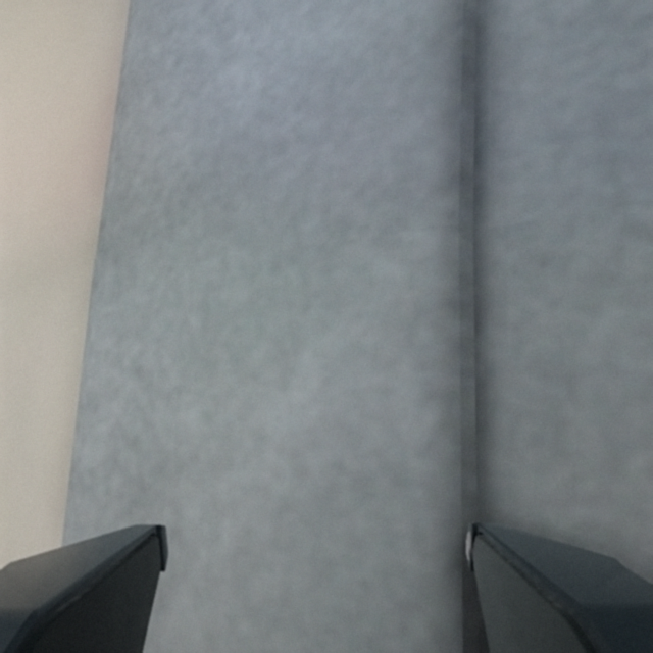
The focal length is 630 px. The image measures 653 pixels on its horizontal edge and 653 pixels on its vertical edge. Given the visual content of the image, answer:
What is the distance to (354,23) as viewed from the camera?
0.329 ft

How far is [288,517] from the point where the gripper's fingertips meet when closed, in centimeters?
2.3

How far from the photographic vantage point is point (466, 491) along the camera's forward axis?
0.251 feet

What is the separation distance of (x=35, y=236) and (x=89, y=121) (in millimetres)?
31

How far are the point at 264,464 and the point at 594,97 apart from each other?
68 millimetres

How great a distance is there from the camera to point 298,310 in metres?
0.095

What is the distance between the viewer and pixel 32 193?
16.2 centimetres

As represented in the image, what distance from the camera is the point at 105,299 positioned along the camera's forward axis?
122mm

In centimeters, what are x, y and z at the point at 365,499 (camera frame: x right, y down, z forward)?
(0.5, 2.3, 8.3)

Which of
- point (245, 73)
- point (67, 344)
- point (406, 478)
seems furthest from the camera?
point (67, 344)

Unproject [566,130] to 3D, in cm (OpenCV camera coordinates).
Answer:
(3.1, -2.6, 8.2)

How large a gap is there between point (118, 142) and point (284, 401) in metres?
0.071

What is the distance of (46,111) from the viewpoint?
6.52 inches

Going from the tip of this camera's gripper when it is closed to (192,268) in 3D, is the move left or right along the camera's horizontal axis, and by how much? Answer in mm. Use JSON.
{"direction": "left", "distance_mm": 24}

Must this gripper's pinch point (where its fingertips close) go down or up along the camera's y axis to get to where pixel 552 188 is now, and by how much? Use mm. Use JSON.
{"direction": "up", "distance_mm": 37}

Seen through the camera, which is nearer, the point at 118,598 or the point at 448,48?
the point at 118,598

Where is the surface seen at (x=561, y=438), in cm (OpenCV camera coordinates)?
(2.8, 1.3, 7.5)

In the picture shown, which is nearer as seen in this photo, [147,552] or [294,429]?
[147,552]

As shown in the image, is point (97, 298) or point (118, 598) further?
point (97, 298)

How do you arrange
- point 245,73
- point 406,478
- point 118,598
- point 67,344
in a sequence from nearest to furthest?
point 118,598, point 406,478, point 245,73, point 67,344

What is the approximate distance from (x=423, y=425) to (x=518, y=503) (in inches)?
0.58

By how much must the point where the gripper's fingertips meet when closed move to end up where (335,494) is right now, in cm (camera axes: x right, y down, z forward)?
(0.1, 0.3, 1.7)

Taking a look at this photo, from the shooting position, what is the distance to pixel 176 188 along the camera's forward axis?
117mm

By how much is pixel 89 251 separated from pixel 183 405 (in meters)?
0.057

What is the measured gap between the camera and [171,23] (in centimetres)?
12.7

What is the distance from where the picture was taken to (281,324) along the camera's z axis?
0.097 meters
